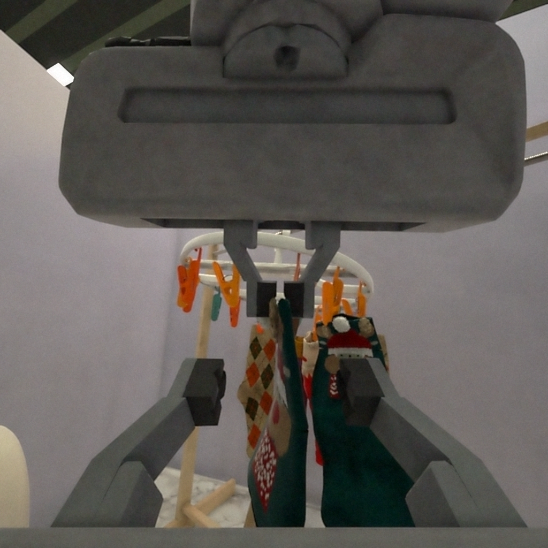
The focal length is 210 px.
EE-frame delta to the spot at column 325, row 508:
4.7 centimetres to the right, then 22.3 centimetres down, then 1.4 centimetres forward
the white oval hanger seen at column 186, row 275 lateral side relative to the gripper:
left
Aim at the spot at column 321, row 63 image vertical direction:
up
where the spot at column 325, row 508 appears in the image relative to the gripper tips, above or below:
below
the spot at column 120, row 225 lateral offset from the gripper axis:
8.8 centimetres to the left
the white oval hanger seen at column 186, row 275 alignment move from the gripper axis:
13.1 centimetres to the left, then 7.2 centimetres down
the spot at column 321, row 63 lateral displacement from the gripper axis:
1.6 centimetres to the right
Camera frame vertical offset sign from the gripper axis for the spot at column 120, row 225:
up
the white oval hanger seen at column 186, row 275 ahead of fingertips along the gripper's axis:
21.2 centimetres
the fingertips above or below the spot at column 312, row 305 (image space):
below
